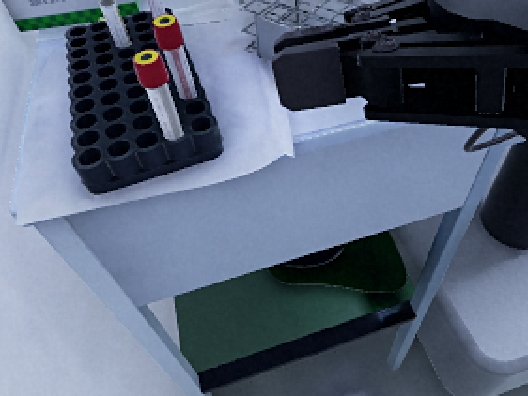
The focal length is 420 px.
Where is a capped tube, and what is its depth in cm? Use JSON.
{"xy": [170, 124], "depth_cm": 26.4}
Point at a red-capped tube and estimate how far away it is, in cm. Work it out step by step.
Position in the image: (151, 59)
Opposite edges: (144, 50), (157, 88)
Span in pixels = √((157 − 144)² + (88 − 50)²) = 40 px
Real span ≈ 2.1 cm
Distance = focal length × real span ÷ span in pixels = 420 × 2.1 ÷ 40 = 22.1 cm
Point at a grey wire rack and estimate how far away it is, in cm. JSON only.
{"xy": [273, 30], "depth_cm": 33.9}
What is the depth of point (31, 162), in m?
0.300
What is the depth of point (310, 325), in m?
0.676
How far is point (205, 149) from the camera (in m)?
0.285
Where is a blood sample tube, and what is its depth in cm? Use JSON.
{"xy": [106, 2], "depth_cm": 32.2}
